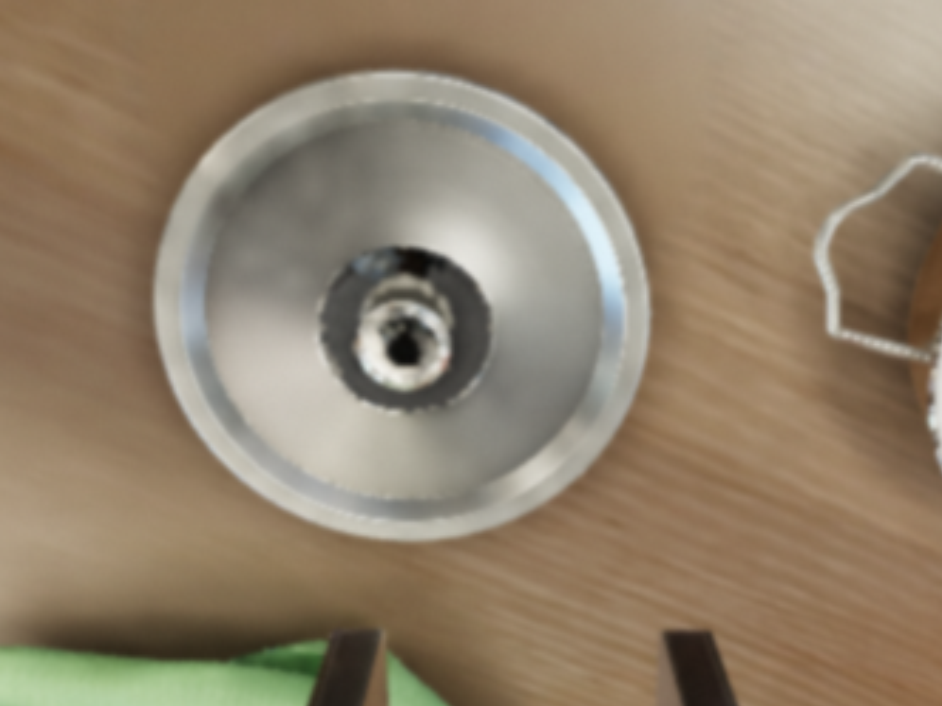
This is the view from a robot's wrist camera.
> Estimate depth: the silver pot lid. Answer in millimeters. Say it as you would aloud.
Two hundred six millimetres.
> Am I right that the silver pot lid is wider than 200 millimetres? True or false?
False.
